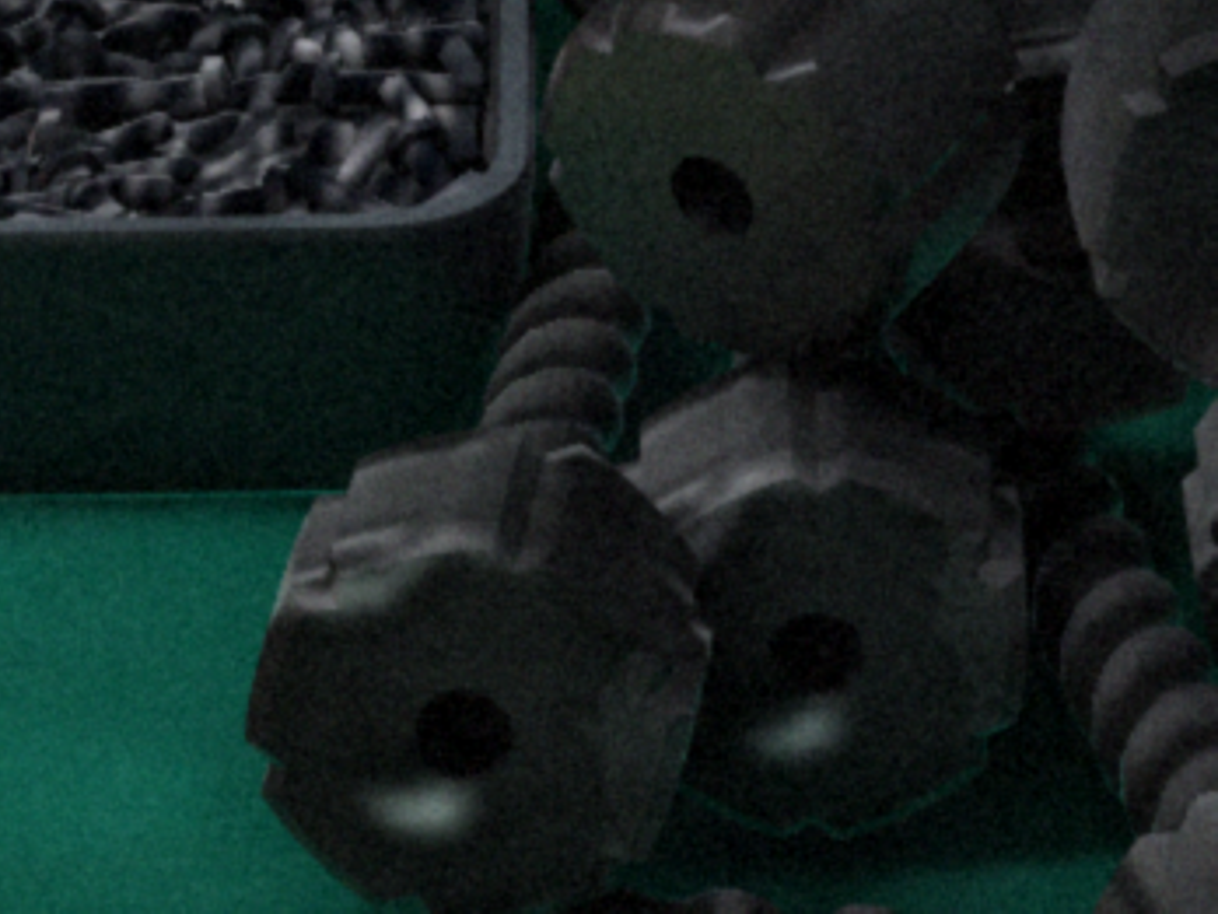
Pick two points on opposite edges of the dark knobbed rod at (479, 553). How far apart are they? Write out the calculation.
Actual size: about 2.4 cm
Endpoints: (315, 498), (713, 631)
Apparent size = sqrt((713 - 315)^2 + (631 - 498)^2) = 420 px
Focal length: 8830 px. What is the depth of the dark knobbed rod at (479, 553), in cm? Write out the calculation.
Depth = focal length * actual size / apparent size = 8830 * 2.4 / 420 = 50.5 cm
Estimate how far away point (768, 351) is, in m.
0.53
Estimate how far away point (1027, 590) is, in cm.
53.4
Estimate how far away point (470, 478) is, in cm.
50.6
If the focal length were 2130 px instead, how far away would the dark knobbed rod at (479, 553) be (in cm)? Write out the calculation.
Depth = focal length * actual size / apparent size = 2130 * 2.4 / 420 = 12.2 cm
